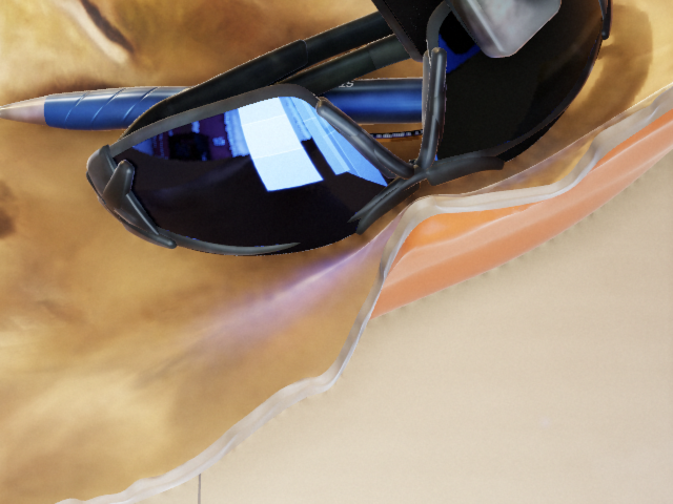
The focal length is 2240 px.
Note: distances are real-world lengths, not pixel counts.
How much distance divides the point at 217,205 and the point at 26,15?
110 mm

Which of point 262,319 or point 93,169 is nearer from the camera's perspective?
point 262,319

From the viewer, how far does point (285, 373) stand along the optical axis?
450 millimetres

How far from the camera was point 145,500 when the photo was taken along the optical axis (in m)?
0.514

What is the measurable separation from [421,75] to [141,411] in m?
0.151

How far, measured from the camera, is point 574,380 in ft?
1.618

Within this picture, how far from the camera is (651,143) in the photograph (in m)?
0.491

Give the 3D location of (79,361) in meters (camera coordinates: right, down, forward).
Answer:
(-0.059, 0.025, 0.513)

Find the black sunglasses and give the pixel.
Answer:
[250,122]

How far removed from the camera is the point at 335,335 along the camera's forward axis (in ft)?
1.483

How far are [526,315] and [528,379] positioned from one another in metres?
0.020

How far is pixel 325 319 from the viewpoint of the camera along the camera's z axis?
457 mm

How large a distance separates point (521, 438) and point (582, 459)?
0.054 feet

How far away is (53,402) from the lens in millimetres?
492

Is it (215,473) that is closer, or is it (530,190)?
(530,190)

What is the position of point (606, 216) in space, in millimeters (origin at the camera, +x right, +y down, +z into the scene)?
(64, -8, 528)

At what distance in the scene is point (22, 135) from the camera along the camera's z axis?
0.591 meters
